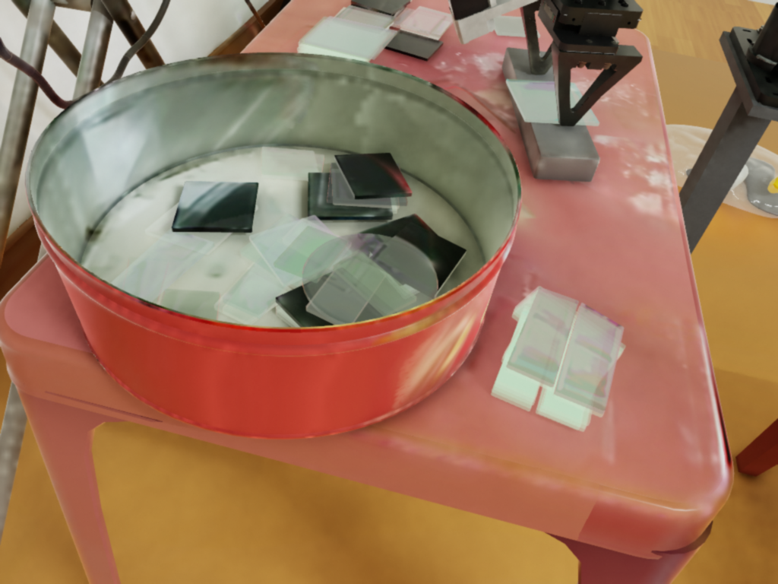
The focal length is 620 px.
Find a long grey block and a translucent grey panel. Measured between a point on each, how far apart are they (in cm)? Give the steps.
Long grey block: at (555, 144), depth ≈ 51.8 cm
Translucent grey panel: at (578, 368), depth ≈ 33.8 cm
Gap across the image ≈ 17.0 cm
Depth gap = 51.8 - 33.8 = 18.0 cm
Distance = sqrt(gap across the image^2 + depth gap^2) = sqrt(17.0^2 + 18.0^2) = 24.8 cm
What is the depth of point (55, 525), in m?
0.826
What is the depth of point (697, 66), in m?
2.112
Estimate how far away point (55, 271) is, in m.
0.390
